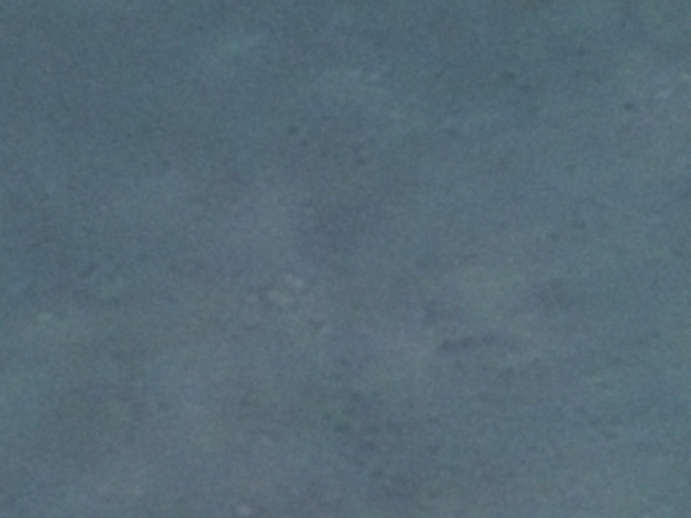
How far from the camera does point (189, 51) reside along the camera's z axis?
98.6cm

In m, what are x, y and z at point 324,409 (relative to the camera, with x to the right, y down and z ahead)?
(-0.003, 0.019, 0.922)

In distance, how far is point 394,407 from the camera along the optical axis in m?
0.92

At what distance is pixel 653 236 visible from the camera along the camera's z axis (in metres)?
0.95

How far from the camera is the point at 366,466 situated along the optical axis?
912 mm

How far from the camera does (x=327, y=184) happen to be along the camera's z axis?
37.88 inches

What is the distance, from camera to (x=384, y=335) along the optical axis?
3.068 feet

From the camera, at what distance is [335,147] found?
96.9 cm

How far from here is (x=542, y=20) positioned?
3.266 feet

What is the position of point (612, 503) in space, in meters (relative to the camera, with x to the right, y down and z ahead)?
(0.034, 0.031, 0.908)

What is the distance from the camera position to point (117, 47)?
0.99 m
